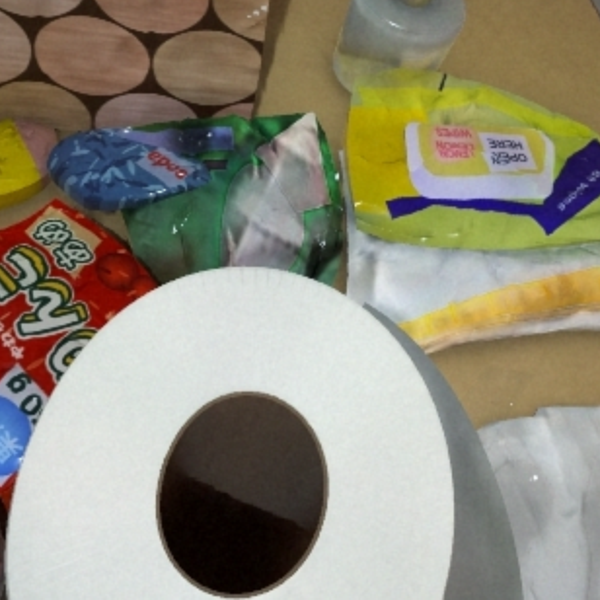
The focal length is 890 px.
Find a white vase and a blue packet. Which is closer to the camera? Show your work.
White vase: pixel (406, 2), depth ≈ 57.9 cm
Blue packet: pixel (137, 176), depth ≈ 52.5 cm
Comparison: 52.5 < 57.9
Answer: blue packet
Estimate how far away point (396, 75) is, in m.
0.592
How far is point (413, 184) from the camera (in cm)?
54.8
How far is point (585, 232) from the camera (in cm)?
56.5
